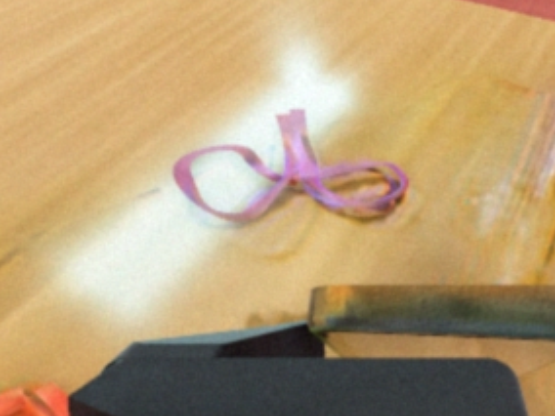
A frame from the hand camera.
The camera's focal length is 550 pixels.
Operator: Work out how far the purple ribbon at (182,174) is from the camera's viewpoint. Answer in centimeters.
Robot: 41.0cm
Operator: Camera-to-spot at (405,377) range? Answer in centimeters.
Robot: 9.0cm
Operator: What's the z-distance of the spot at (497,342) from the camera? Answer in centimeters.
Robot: 14.0cm
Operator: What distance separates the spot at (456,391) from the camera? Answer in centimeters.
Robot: 8.3cm
